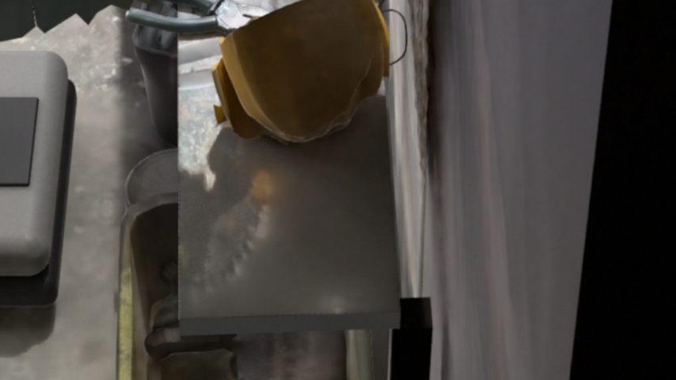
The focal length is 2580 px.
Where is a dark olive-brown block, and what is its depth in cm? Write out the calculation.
Pixel: (209, 375)
Opposite edges: (160, 371), (237, 367)
Size in pixels = √((237 - 160)² + (371 - 367)²) = 77 px
Real size ≈ 12.3 cm
Distance from the camera = focal length × real size / size in pixels = 2580 × 12.3 / 77 = 412.1 cm
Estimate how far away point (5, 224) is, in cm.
425.8
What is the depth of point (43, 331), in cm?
436.7
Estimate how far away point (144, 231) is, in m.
4.15
